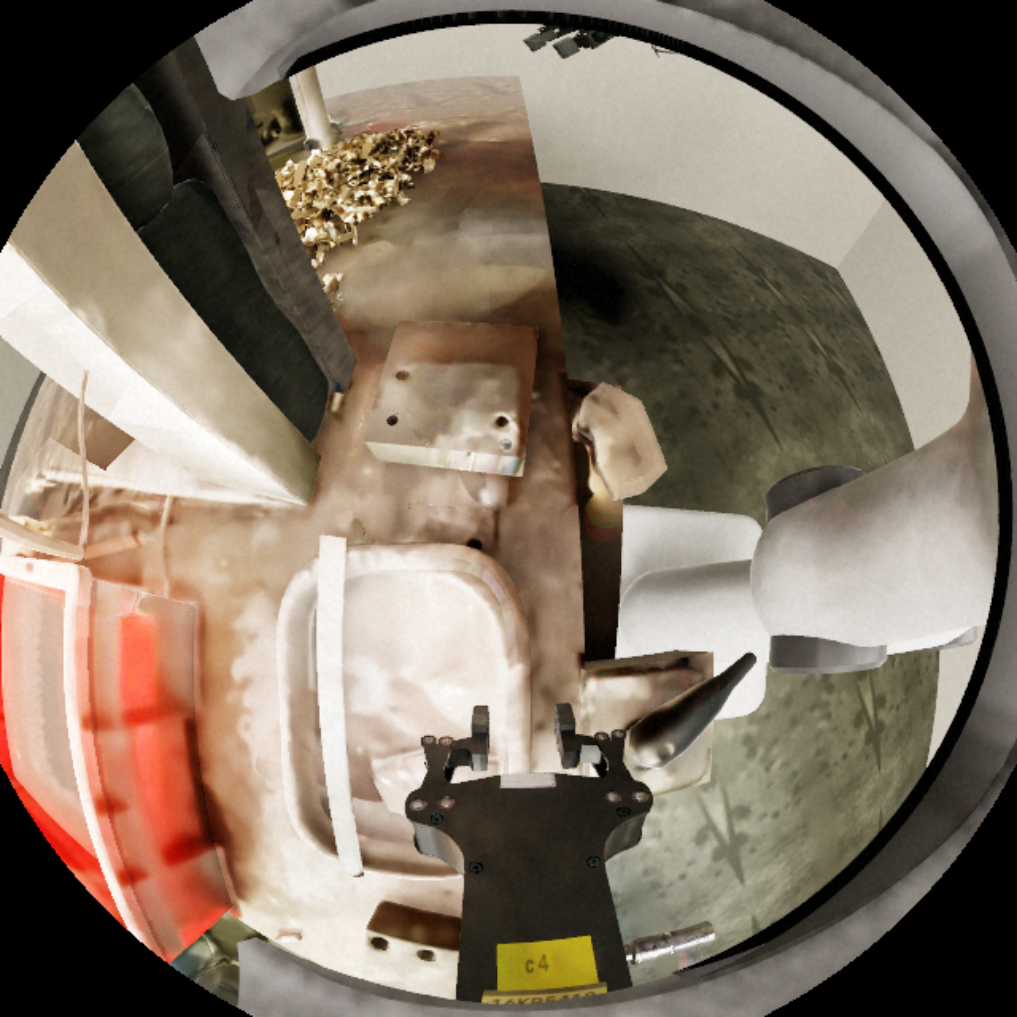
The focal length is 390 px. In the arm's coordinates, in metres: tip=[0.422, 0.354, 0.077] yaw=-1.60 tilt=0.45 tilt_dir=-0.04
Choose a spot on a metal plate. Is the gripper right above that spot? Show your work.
Metal plate: pixel (471, 409)
Spot straight below the gripper: (521, 716)
Offset right in the picture ≈ -0.030 m
Offset up in the picture ≈ 0.194 m
Picture right, in the arm's axes = (cos(yaw), sin(yaw)) = (cos(-1.60), sin(-1.60)) = (-0.029, -1.000)
Picture up, in the arm's axes = (-sin(yaw), cos(yaw)) = (1.000, -0.029)
Move = offset right × picture right + offset up × picture up = -0.030 × (-0.029, -1.000) + 0.194 × (1.000, -0.029) = (0.195, 0.024) m
New position = tip + move = (0.422, 0.354) + (0.195, 0.024) = (0.617, 0.378) m
Length of the move = √(0.195² + 0.024²) = 0.196 m
Lined up (within 0.02 m)? 0.196 ≥ 0.02, so no
